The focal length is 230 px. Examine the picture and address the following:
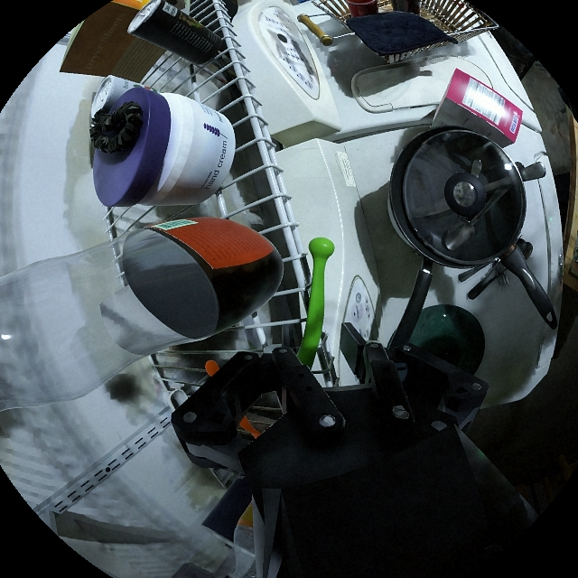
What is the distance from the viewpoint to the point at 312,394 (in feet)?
0.256

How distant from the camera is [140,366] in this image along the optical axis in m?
0.327

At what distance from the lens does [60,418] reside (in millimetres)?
173

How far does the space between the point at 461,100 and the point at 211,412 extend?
42.0 centimetres

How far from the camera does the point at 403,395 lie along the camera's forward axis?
74 millimetres

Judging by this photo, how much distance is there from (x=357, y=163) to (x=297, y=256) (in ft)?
1.120

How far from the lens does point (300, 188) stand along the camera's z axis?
39.0 cm

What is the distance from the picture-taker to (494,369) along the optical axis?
0.376 meters

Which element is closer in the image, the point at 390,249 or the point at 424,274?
the point at 424,274

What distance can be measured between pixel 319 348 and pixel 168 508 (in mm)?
453

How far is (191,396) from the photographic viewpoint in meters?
0.080

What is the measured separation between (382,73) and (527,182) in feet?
1.231

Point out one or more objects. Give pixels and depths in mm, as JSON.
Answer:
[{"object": "black frying pan", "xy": [396, 188], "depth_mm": 289}, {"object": "plastic bottle", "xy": [52, 313], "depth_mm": 46}, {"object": "purple lidded white jar", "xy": [196, 141], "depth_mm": 124}, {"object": "green plastic utensil", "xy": [321, 252], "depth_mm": 155}, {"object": "dark blue cloth", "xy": [383, 41], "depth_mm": 210}, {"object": "glass lid", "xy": [456, 205], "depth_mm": 212}]

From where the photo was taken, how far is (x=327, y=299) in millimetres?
378

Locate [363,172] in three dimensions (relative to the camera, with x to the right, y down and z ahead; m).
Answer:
(0.145, -0.226, 0.401)

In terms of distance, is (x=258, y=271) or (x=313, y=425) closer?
(x=313, y=425)

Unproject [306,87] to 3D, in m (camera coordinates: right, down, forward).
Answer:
(0.033, -0.374, 0.318)

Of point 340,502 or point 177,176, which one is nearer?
point 340,502
